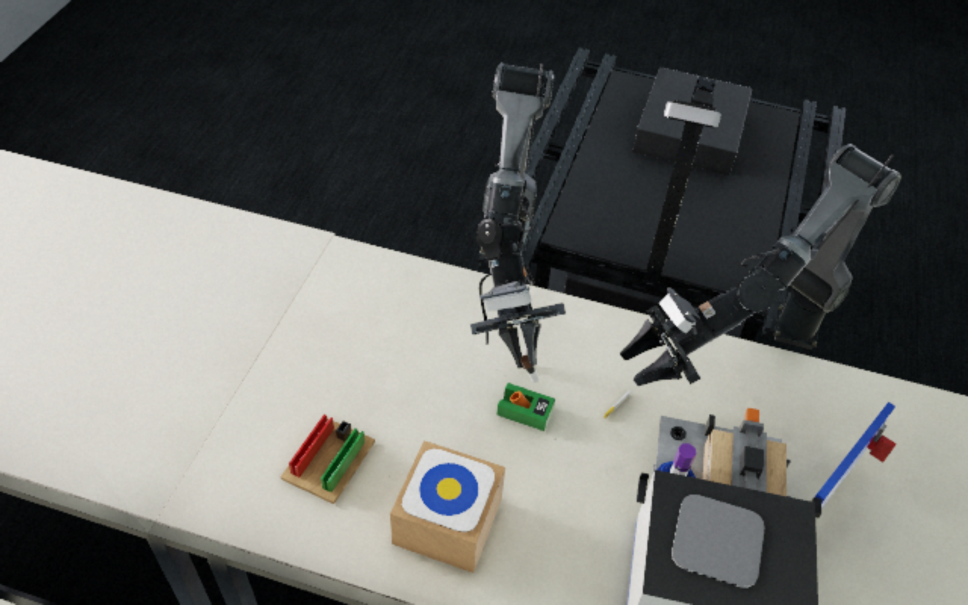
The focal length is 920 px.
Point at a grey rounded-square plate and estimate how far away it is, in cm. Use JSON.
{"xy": [738, 539], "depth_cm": 131.5}
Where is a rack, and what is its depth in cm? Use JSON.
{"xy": [335, 440], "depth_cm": 158.4}
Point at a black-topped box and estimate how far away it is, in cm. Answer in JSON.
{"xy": [784, 551], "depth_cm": 131.0}
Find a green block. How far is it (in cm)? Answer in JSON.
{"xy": [519, 404], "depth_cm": 162.3}
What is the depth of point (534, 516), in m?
1.518
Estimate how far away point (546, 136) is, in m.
2.168
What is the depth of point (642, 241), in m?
1.958
